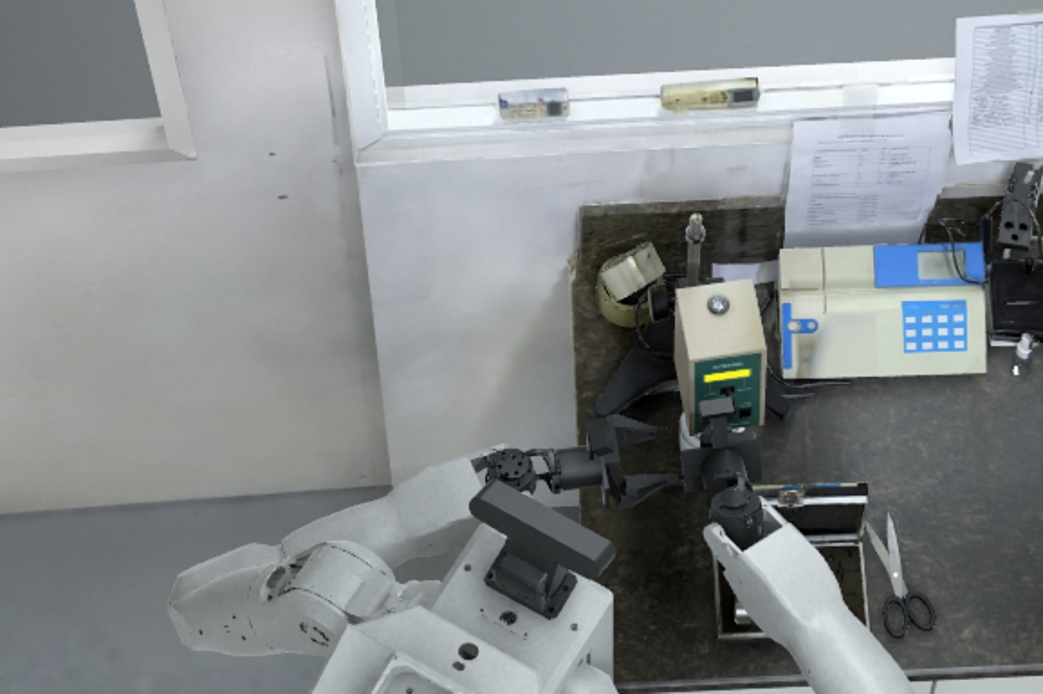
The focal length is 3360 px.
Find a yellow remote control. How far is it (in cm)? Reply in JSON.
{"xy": [668, 98], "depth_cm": 453.9}
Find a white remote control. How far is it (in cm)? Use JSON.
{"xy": [511, 101], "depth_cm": 454.0}
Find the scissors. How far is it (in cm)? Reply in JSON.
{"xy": [883, 554], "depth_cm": 463.1}
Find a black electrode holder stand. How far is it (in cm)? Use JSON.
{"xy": [1006, 282], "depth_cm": 474.4}
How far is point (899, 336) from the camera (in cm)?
471.9
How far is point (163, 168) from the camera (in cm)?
465.8
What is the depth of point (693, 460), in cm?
437.4
